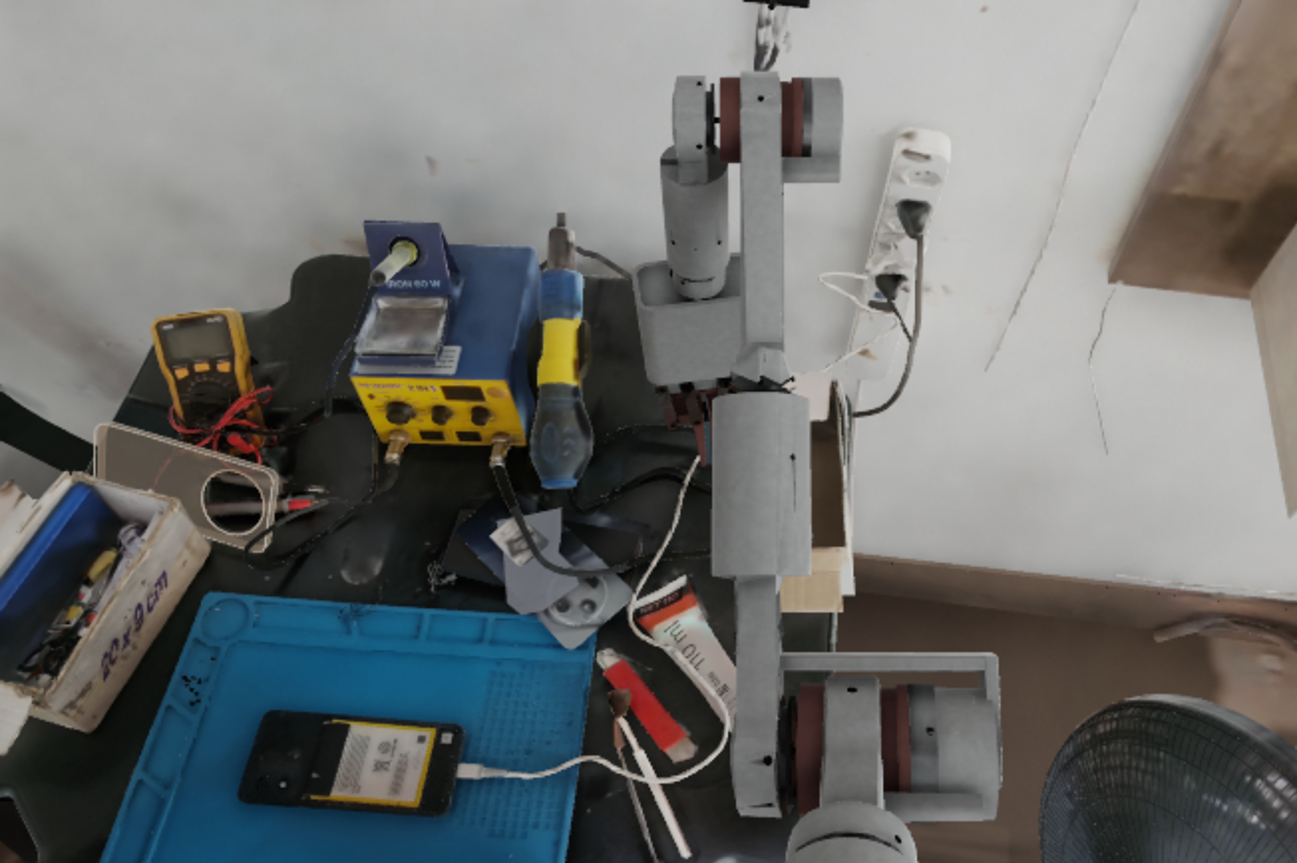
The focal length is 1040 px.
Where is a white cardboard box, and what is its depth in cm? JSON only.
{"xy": [84, 702], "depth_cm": 83.2}
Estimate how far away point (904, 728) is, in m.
0.51
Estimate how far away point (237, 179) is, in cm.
113.2
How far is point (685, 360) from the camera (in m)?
0.72
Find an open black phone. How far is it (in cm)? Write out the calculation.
Pixel: (351, 762)
Edge pixels: (248, 756), (507, 774)
Span in pixels = sqrt((507 - 248)**2 + (774 - 756)**2) = 260 px
Actual span ~ 21.0 cm
Distance from the camera = focal length * actual span / span in pixels = 1040 * 21.0 / 260 = 84.0 cm
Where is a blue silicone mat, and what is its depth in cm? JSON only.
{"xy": [444, 655], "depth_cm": 90.2}
